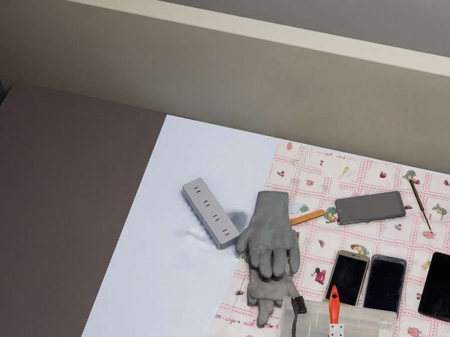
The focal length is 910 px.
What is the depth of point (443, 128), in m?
2.09
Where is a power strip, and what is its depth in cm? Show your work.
Pixel: (198, 195)
Edge pixels: (201, 219), (221, 206)
Size in pixels = sqrt((221 - 201)^2 + (219 - 206)^2) = 24 px
True size ≈ 5.5 cm
Distance = focal length * true size / size in pixels = 910 * 5.5 / 24 = 208.5 cm
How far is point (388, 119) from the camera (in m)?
2.11
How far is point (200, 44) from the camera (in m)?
2.08
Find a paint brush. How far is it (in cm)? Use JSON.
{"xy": [334, 309], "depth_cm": 188.2}
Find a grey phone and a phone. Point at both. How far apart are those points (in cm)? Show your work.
Grey phone: at (391, 209), depth ≈ 213.0 cm
Phone: at (388, 279), depth ≈ 201.7 cm
Gap in the image plane ≈ 15.3 cm
Depth gap = 213.0 - 201.7 = 11.3 cm
Straight-line distance = sqrt(gap in the image plane^2 + depth gap^2) = sqrt(15.3^2 + 11.3^2) = 19.0 cm
